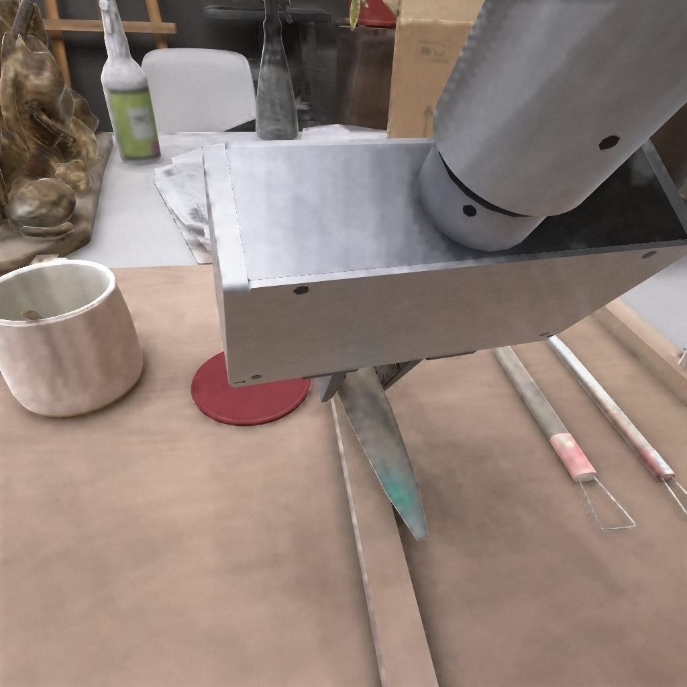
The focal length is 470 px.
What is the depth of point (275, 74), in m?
0.855
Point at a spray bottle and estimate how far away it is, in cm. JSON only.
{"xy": [129, 91], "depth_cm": 70.0}
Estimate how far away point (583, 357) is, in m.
0.400
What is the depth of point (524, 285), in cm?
14.9
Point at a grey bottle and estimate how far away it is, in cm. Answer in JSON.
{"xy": [271, 102], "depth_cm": 87.4}
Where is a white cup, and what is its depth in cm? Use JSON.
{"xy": [64, 365], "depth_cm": 29.8}
